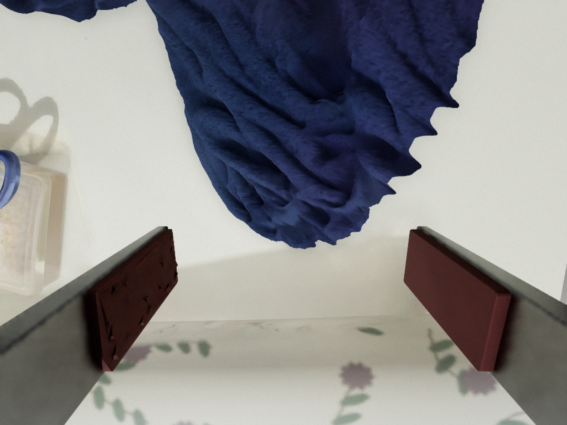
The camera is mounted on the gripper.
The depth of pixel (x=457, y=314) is 72 millimetres.
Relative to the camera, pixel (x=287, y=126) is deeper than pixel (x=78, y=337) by 161 millimetres.
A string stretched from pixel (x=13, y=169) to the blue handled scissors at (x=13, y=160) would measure 7 millimetres.
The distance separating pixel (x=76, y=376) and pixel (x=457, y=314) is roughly 89 millimetres.
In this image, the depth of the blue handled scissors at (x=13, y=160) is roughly 225 millimetres.
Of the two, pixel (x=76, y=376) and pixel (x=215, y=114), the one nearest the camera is pixel (x=76, y=376).
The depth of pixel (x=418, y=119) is 218 millimetres.
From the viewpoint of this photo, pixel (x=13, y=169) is 226 millimetres away.
